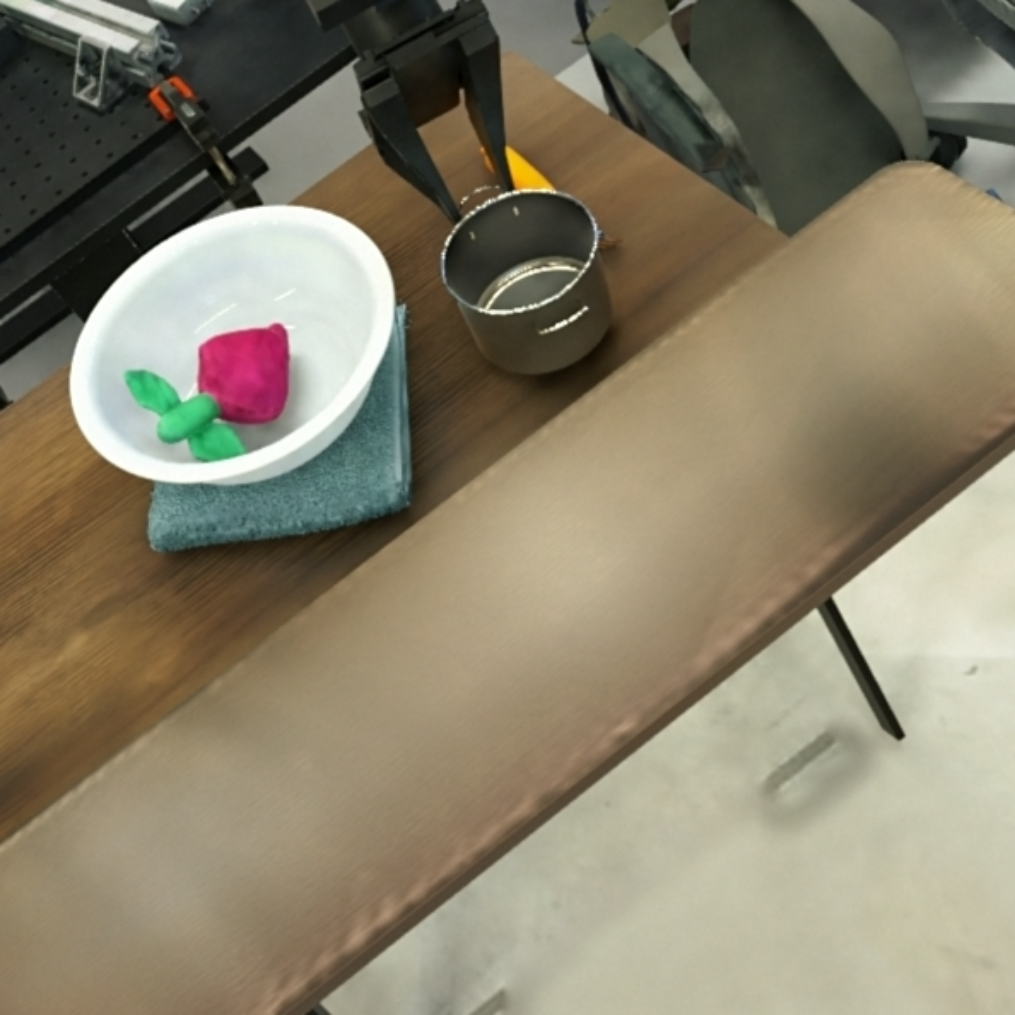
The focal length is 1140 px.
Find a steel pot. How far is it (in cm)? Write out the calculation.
Pixel: (518, 270)
Endpoints: (507, 193), (543, 372)
Apparent size = √((543 − 507)² + (372 − 193)²) = 183 px
True size ≈ 11.2 cm
Distance from the camera = focal length × true size ÷ apparent size = 1140 × 11.2 ÷ 183 = 69.8 cm
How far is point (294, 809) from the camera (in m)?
0.471
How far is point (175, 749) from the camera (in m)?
0.504
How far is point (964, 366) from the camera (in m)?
0.478
